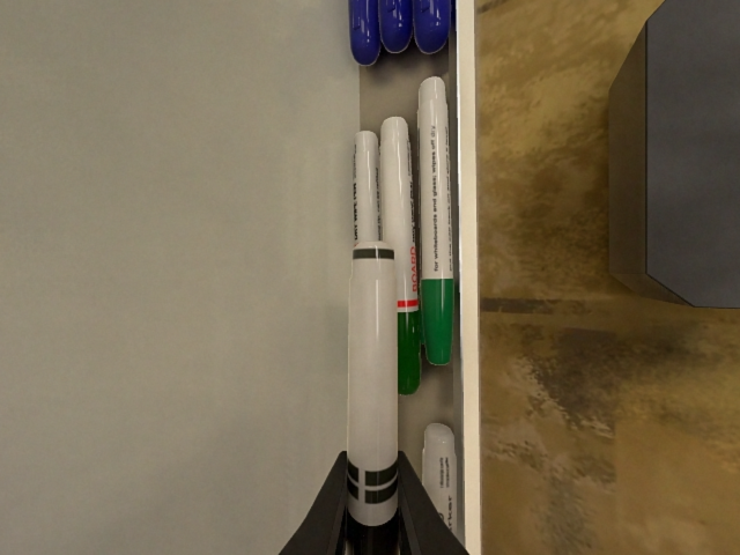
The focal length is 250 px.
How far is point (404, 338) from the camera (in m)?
0.126
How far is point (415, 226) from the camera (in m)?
0.141
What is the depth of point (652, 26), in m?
0.469
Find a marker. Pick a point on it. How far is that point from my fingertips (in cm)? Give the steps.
Where the fingertips would meet: pixel (372, 463), depth ~ 9.6 cm
Marker: pixel (369, 475), depth ~ 7.8 cm
Ahead = object depth - fingertip depth = 7.8 - 9.6 = -1.8 cm
Right of the fingertips ~ -0.1 cm
Down from the fingertips ~ -1.0 cm
Straight-line distance = sqrt(ahead**2 + right**2 + down**2) = sqrt((-1.8)**2 + (-0.1)**2 + (-1.0)**2) = 2.1 cm
